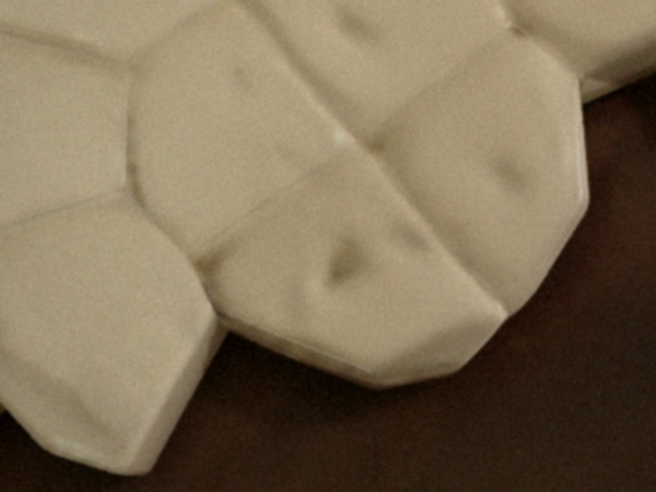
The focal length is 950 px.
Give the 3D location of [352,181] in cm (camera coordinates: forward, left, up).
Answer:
(21.3, -0.5, 1.4)

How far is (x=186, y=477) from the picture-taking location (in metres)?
0.219

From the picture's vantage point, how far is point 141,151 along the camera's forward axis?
217 mm

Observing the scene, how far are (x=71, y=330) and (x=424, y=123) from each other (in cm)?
9.1

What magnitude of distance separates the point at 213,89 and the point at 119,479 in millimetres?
93

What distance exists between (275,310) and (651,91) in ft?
0.363

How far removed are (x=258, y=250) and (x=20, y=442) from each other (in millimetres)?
75

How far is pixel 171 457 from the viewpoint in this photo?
221 mm

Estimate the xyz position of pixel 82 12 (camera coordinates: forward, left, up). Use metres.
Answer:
(0.227, 0.059, 0.056)

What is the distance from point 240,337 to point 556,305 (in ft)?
0.248

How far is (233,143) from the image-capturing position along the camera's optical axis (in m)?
0.217

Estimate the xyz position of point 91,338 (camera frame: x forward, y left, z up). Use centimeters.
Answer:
(20.5, 5.1, -2.0)

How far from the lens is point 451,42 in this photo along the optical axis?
22.0 cm

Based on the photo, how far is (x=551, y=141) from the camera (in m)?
0.212

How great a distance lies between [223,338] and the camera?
0.737ft

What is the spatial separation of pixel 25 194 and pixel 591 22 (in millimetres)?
135

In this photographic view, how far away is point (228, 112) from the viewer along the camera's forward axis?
0.219 meters

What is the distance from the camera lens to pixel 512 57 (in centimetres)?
21.8
